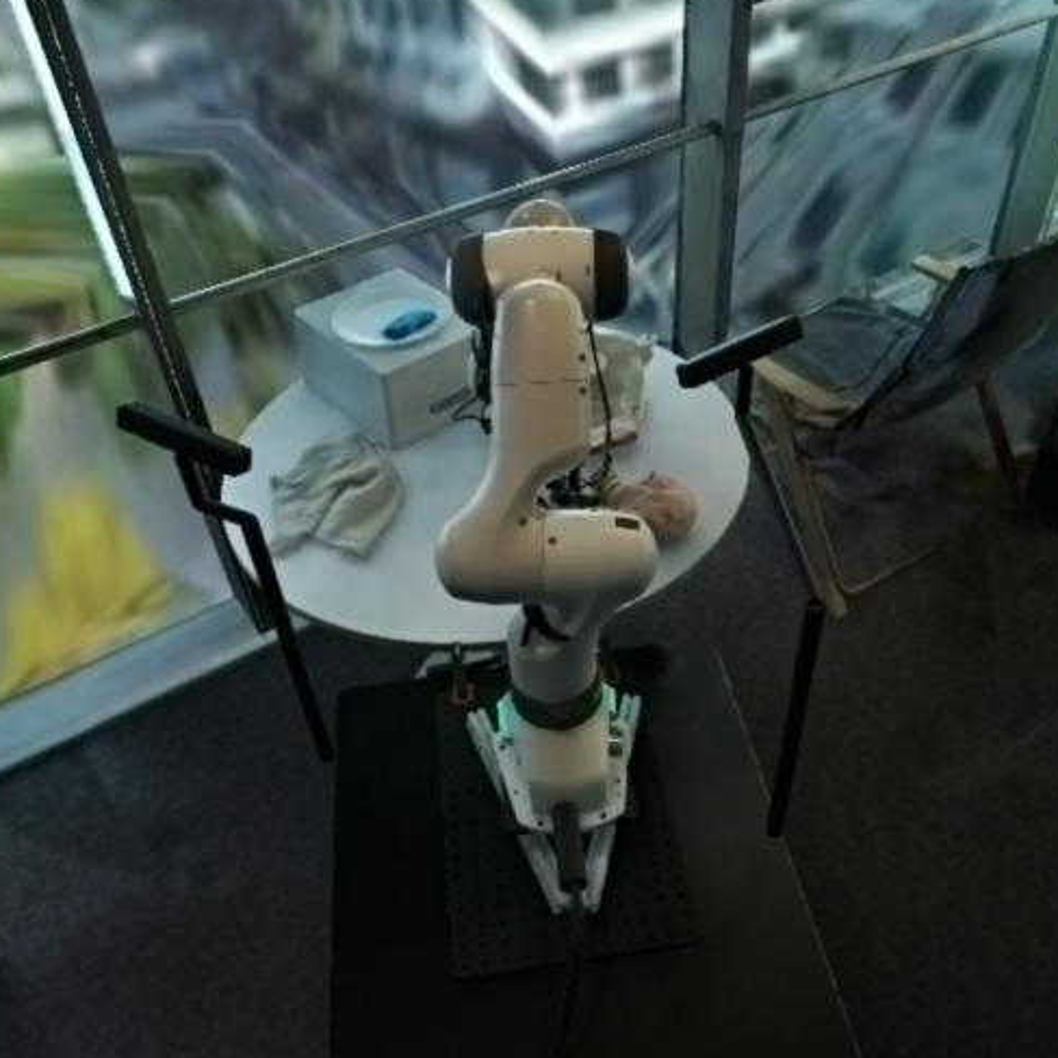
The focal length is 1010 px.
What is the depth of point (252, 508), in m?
1.86
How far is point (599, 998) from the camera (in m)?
1.20
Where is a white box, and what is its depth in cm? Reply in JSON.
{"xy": [378, 389], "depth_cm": 189.4}
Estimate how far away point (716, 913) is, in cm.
126.9
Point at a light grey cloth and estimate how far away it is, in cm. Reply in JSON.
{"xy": [358, 488], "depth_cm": 182.3}
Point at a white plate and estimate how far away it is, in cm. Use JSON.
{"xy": [373, 315], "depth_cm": 201.5}
